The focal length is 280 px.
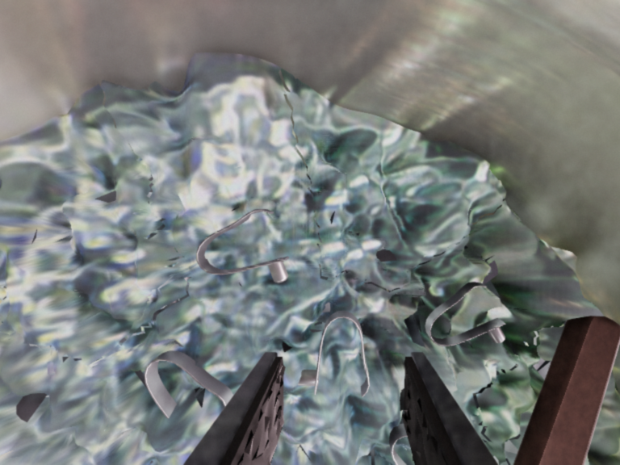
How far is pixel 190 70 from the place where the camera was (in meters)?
0.105

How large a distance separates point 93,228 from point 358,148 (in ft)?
0.362

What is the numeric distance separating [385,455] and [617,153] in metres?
0.147

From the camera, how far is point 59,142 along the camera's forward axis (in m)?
0.114

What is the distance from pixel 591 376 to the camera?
100 millimetres

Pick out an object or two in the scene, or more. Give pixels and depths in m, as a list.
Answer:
- curved metal clip (312, 380): 0.115 m

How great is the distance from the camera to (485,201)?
0.116 m

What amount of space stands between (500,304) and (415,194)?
0.062 meters

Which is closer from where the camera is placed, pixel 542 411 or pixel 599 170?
pixel 599 170

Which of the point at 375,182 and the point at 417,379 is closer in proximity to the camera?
the point at 417,379

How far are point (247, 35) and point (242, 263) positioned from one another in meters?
0.085

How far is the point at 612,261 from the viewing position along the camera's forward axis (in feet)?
0.324

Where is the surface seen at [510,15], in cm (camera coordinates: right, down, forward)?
(4.9, -5.2, 6.2)

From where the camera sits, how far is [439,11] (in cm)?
6.9

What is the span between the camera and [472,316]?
0.125 m

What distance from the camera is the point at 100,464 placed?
11.8 cm

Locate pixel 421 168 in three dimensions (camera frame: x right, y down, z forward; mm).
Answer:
(50, -29, 120)
